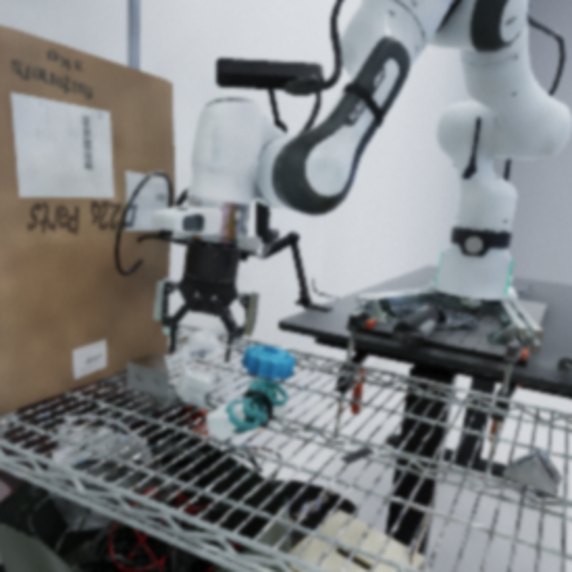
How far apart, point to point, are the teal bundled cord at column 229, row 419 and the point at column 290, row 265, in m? 1.456
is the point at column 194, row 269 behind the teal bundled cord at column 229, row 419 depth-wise yep
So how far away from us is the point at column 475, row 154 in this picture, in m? 1.157
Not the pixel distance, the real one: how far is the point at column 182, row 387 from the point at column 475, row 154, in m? 0.770
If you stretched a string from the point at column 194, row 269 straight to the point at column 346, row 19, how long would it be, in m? 1.714
